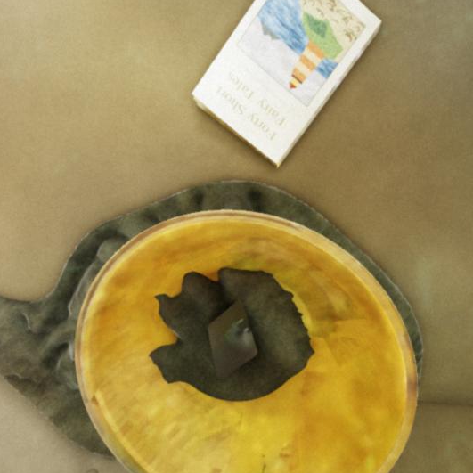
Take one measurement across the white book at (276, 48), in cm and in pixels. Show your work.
Physical size ≈ 12.9 cm
Edge pixels: (240, 22), (333, 91)
Apparent size = √((333 − 240)² + (91 − 22)²) = 116 px
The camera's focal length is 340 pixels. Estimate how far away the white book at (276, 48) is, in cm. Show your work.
Depth = focal length × physical size ÷ apparent size = 340 × 12.9 ÷ 116 = 37.8 cm
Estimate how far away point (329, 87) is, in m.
0.39
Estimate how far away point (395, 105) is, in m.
0.41
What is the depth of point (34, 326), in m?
0.42
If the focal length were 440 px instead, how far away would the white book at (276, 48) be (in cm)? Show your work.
Depth = focal length × physical size ÷ apparent size = 440 × 12.9 ÷ 116 = 48.9 cm
